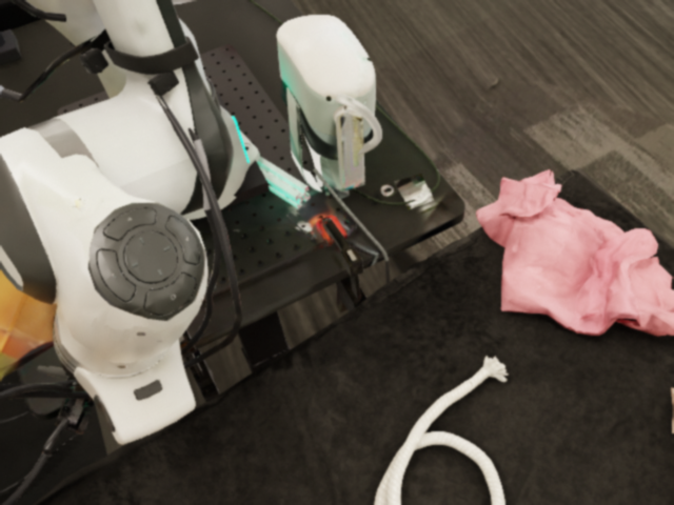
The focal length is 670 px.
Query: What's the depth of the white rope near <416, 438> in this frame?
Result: The white rope near <416, 438> sits 705 mm from the camera.
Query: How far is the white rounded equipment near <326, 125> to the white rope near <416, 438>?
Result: The real-world distance between the white rounded equipment near <326, 125> and the white rope near <416, 438> is approximately 361 mm.
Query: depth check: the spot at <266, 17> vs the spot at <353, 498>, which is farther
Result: Of the spot at <266, 17> and the spot at <353, 498>, the one sitting further away is the spot at <266, 17>.
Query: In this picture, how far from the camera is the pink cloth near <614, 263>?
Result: Seen from the camera, the pink cloth near <614, 263> lies at a depth of 784 mm.
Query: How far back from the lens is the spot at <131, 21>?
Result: The spot at <131, 21> has a depth from the camera of 432 mm.
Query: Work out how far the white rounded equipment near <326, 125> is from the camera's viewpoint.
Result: The distance between the camera and the white rounded equipment near <326, 125> comes out to 775 mm.
